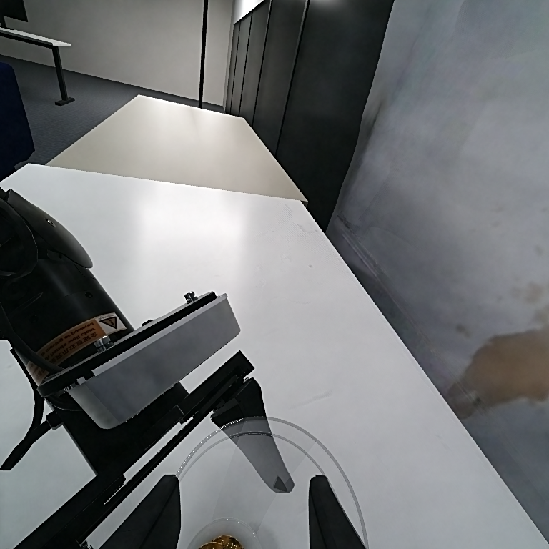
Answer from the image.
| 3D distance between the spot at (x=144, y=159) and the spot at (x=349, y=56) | 129 centimeters |
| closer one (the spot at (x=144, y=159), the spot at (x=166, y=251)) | the spot at (x=166, y=251) |
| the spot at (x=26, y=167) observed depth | 63 centimeters |
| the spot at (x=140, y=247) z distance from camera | 49 centimeters |
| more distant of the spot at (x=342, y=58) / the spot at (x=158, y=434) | the spot at (x=342, y=58) |
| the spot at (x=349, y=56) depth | 144 centimeters |
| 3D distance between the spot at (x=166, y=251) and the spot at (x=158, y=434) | 40 centimeters |
